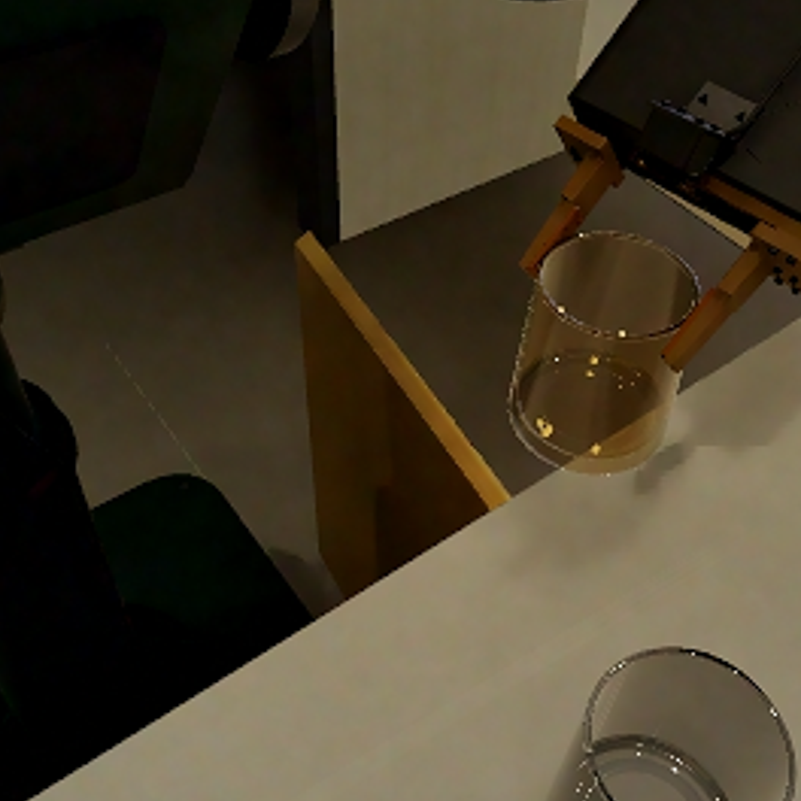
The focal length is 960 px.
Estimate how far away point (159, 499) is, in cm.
123.4
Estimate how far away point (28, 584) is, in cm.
75.7
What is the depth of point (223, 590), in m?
1.146
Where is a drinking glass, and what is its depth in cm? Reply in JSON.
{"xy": [587, 356], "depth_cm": 39.9}
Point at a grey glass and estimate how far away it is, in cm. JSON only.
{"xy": [693, 741], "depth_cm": 38.6}
